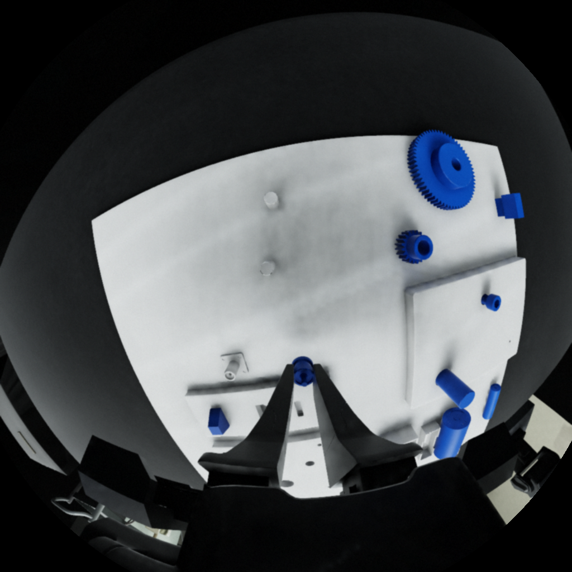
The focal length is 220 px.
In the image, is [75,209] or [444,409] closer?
[75,209]

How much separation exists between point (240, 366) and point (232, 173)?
0.13 metres

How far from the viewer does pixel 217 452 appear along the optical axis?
166 millimetres

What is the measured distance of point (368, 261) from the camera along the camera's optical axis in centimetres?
14.1

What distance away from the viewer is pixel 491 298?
4.71 inches

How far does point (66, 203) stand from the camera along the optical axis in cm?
13.7

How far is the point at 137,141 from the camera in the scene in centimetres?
12.9

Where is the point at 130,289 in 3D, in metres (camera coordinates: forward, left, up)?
(0.146, 0.121, -0.002)

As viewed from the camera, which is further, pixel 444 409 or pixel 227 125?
pixel 444 409

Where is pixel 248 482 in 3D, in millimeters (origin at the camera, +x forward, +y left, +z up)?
(60, 14, -74)

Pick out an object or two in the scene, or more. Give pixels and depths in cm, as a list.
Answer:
- slim blue cylinder (491, 406): 15.7 cm
- large blue cylinder (449, 448): 14.4 cm
- blue block (514, 207): 10.7 cm

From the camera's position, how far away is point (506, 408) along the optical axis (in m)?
0.18

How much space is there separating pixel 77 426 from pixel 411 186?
52.3 centimetres

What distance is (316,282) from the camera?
5.66 inches

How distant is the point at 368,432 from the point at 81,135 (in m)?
0.33

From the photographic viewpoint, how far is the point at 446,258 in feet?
0.46

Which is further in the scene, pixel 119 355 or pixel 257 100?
pixel 119 355

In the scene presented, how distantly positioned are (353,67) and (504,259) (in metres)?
0.22
